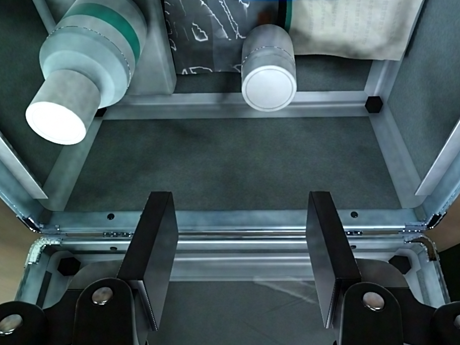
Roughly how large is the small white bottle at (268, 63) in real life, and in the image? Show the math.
Real span: about 5.6 cm
Endpoints: (267, 24), (270, 111)
Apparent span = sqrt((270 - 267)^2 + (111 - 24)^2) = 87 px
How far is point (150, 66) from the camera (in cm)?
22.7
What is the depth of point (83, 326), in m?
0.068
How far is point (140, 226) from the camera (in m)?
0.097
